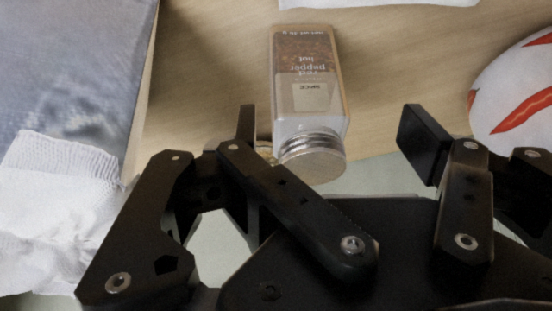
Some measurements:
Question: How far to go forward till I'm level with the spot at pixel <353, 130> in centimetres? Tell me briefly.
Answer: Roughly 14.9 cm ahead of the tips.

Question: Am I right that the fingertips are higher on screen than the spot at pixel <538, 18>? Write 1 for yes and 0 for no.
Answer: 0.

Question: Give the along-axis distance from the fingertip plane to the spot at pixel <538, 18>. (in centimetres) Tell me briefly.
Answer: Around 9.5 cm forward.

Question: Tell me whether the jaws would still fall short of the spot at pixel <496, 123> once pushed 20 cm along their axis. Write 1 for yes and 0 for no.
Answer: 0

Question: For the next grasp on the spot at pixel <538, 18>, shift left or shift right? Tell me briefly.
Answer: Should be right.

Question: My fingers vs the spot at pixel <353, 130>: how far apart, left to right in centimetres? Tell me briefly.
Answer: Maybe 6.0 cm to the right.

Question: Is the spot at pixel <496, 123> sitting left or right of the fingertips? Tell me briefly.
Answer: Going by the photo, right.

